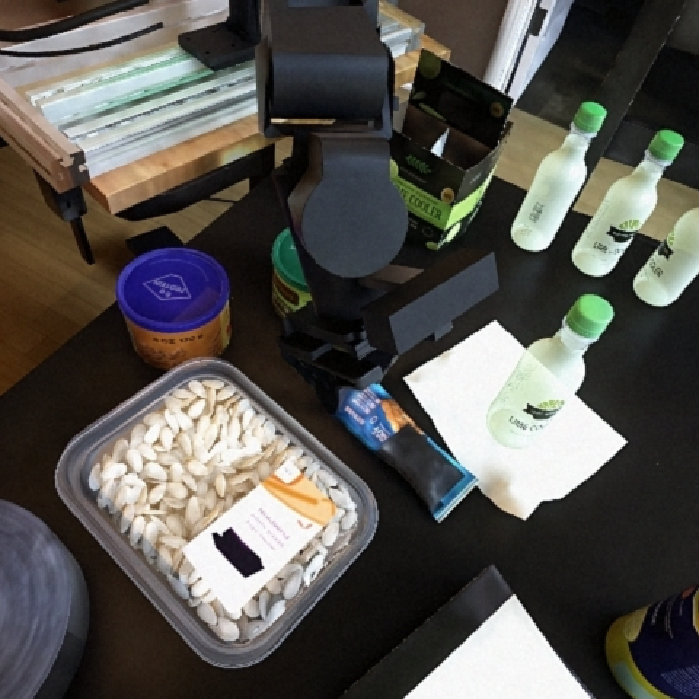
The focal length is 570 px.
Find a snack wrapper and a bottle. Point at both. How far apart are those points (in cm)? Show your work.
Snack wrapper: pixel (370, 414), depth ≈ 48.0 cm
Bottle: pixel (533, 382), depth ≈ 42.0 cm
Gap across the image ≈ 12.3 cm
Depth gap = 48.0 - 42.0 = 6.0 cm
Distance = √(gap across the image² + depth gap²) = √(12.3² + 6.0²) = 13.7 cm
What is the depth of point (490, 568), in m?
0.388
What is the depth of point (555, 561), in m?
0.441
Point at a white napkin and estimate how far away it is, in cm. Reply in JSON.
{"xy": [530, 471], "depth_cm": 47.9}
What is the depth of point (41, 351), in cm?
130.9
